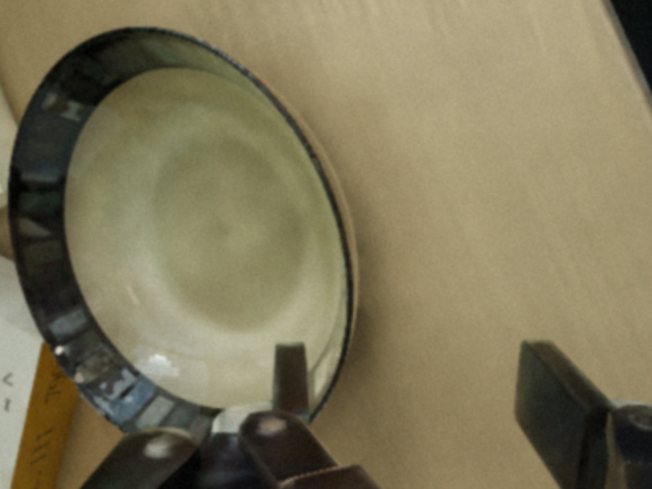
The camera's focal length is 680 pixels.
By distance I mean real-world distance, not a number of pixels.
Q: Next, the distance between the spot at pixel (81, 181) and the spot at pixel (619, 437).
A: 309mm
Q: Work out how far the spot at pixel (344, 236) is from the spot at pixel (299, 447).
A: 149mm
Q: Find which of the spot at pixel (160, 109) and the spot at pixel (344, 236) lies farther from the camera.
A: the spot at pixel (160, 109)
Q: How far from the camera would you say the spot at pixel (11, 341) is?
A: 396mm
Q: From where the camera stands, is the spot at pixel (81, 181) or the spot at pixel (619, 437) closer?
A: the spot at pixel (619, 437)
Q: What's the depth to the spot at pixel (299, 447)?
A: 112mm
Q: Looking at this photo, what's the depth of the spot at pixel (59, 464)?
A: 478mm
